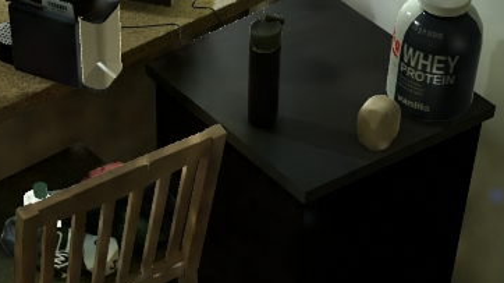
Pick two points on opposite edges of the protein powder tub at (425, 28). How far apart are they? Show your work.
Real span ≈ 19.6 cm
Opposite edges: (391, 53), (478, 64)
Span in the image = √((478 - 391)² + (64 - 53)²) = 88 px
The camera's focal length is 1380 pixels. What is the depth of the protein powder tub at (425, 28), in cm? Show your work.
Depth = focal length × real span / span in the image = 1380 × 19.6 / 88 = 307.4 cm
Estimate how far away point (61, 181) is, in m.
3.100
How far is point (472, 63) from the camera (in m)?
3.056
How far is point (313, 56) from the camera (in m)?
3.266
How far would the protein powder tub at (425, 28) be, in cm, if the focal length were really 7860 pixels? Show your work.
Depth = focal length × real span / span in the image = 7860 × 19.6 / 88 = 1750.6 cm
